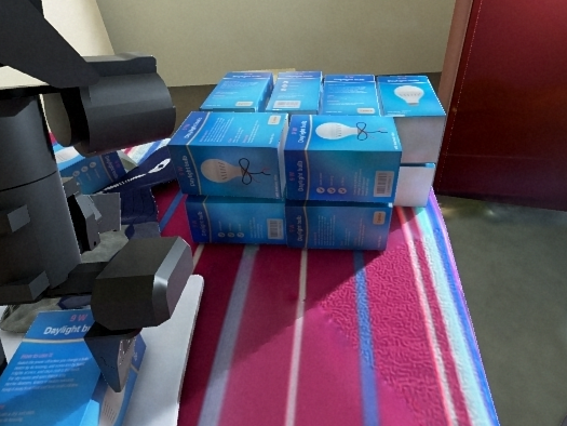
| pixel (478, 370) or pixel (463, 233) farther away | Pixel (463, 233) |
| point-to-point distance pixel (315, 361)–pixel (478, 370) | 14 centimeters |
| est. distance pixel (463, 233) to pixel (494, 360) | 50 centimeters |
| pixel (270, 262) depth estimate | 41 centimeters |
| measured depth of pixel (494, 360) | 107 centimeters |
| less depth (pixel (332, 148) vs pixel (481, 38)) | Pixel (332, 148) |
